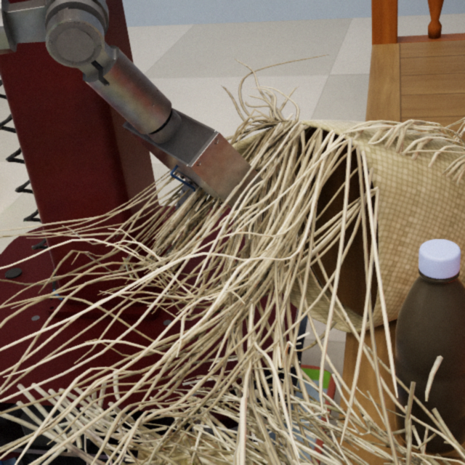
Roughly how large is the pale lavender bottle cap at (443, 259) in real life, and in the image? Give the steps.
True span ≈ 3.3 cm
Opposite edges: (418, 259), (460, 259)
Span in pixels = 460 − 418 = 42 px
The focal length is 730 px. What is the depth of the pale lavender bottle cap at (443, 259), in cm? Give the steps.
Depth = focal length × true span ÷ span in pixels = 730 × 3.3 ÷ 42 = 57.4 cm
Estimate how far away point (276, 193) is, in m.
0.751
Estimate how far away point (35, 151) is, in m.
0.969
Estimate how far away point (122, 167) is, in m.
0.974
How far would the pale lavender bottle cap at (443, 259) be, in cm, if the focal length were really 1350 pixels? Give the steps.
Depth = focal length × true span ÷ span in pixels = 1350 × 3.3 ÷ 42 = 106.1 cm
